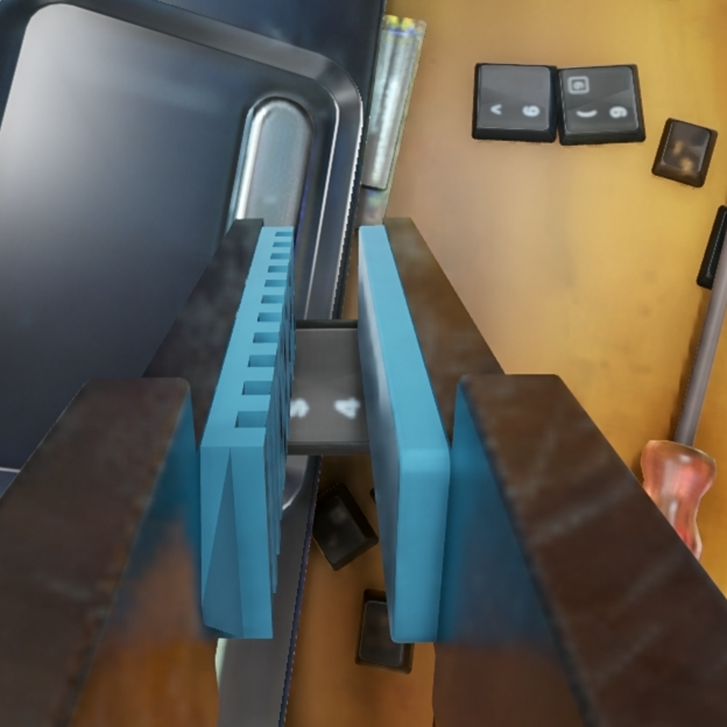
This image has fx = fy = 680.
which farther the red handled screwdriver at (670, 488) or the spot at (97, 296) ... The red handled screwdriver at (670, 488).
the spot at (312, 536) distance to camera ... 5.3 inches.
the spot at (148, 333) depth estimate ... 4.1 inches.
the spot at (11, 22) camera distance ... 3.8 inches.
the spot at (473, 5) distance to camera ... 5.9 inches.
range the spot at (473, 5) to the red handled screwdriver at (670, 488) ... 4.3 inches.
